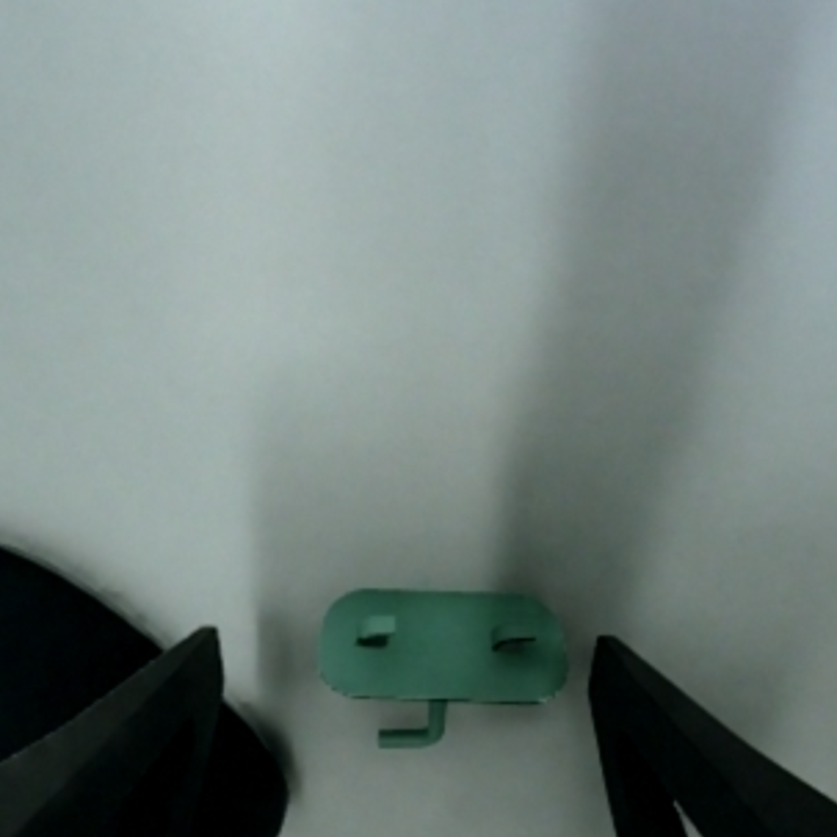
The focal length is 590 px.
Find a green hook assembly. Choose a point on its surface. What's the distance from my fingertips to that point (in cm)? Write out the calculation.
Where the fingertips would meet: at (406, 658), depth ≈ 10.6 cm
Green hook assembly: at (465, 639), depth ≈ 11.2 cm
Ahead = object depth - fingertip depth = 11.2 - 10.6 = 0.6 cm
Right of the fingertips ≈ 1.1 cm
Down from the fingertips ≈ -0.1 cm
Total distance = √(ahead² + right² + down²) = √(0.6² + 1.1² + (-0.1)²) = 1.3 cm
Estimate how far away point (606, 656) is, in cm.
9.8
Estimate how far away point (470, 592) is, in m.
0.121
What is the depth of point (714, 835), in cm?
6.5
